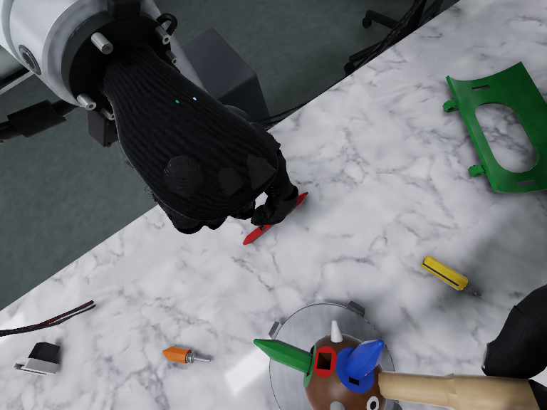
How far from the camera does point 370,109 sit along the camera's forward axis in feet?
1.271

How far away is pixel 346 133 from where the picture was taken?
15.01 inches

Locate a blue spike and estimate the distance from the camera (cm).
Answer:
[357, 359], 14.4 cm

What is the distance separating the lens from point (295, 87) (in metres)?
1.399

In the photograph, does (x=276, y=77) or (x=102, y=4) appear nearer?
(x=102, y=4)

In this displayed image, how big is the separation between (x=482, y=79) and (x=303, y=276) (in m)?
0.398

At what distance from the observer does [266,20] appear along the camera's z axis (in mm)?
1663

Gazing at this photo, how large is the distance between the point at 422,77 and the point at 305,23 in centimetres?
153.9

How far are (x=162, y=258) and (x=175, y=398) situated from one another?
0.599 ft

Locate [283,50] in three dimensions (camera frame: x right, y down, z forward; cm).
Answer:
(6.1, -98.4, 152.7)

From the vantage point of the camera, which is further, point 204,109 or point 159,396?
point 159,396

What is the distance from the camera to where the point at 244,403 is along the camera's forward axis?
28.4cm

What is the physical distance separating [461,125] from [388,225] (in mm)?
187

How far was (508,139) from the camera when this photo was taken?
326mm

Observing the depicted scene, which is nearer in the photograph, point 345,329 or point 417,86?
point 345,329

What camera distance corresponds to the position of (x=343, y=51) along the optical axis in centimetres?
142.0

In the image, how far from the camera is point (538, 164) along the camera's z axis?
0.301 m

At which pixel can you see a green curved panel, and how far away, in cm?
(519, 99), 33.0 cm

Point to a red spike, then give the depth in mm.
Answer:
[256, 234], 342 mm

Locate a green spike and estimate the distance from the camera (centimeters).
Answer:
(297, 362), 17.7 centimeters

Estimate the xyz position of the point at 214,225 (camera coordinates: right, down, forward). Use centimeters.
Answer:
(-4.7, 1.7, 19.1)
